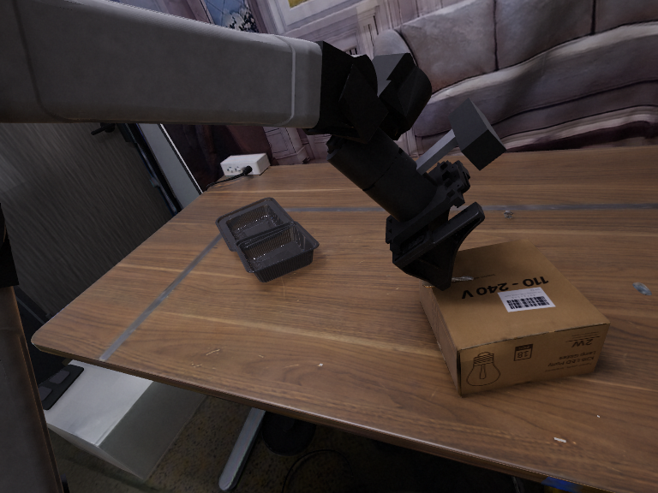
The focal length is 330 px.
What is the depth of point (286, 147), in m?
1.045
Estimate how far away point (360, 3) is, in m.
0.748
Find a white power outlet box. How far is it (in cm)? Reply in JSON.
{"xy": [230, 166], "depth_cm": 106.3}
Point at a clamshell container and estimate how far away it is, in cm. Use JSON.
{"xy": [274, 252], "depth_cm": 69.5}
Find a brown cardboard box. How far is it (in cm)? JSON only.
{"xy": [483, 324], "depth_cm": 35.5}
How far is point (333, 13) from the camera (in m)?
0.773
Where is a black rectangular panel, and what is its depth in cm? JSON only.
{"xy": [50, 396], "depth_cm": 124.2}
